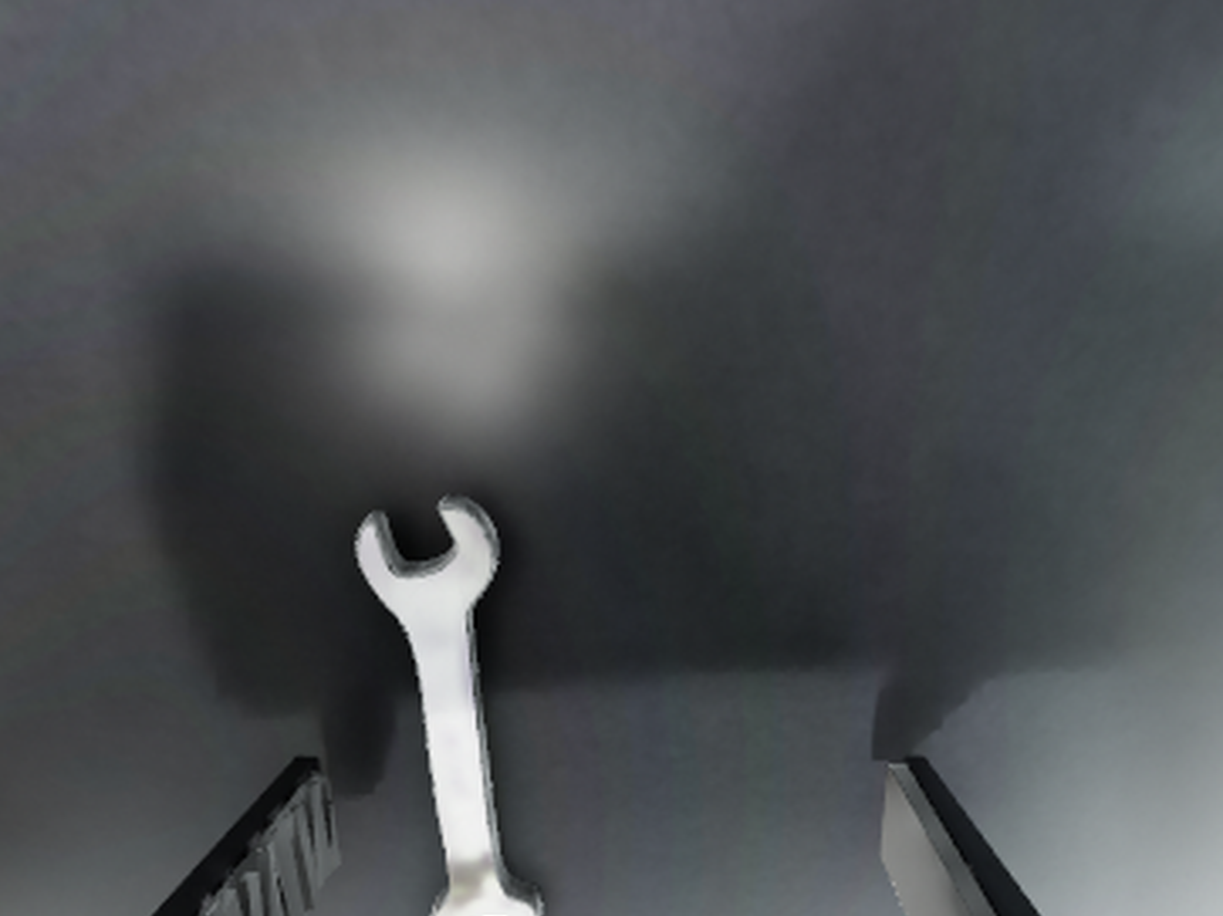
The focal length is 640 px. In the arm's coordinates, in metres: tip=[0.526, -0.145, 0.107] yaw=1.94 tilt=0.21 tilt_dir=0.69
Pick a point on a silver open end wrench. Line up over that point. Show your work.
Silver open end wrench: at (457, 772)
Where the gripper would land: (610, 750)
Offset right in the picture ~ -0.028 m
Offset up in the picture ~ 0.002 m
Picture right, in the arm's axes = (cos(yaw), sin(yaw)) = (cos(1.94), sin(1.94)) = (-0.361, 0.933)
Picture up, in the arm's axes = (-sin(yaw), cos(yaw)) = (-0.933, -0.361)
Move = offset right * picture right + offset up * picture up = -0.028 * (-0.361, 0.933) + 0.002 * (-0.933, -0.361) = (0.008, -0.027) m
Goal = tip + move = (0.526, -0.145) + (0.008, -0.027) = (0.534, -0.172) m
Distance to move = sqrt(0.008**2 + (-0.027)**2) = 0.028 m
Lined up before the move (within 0.02 m)? 0.028 >= 0.02, so no
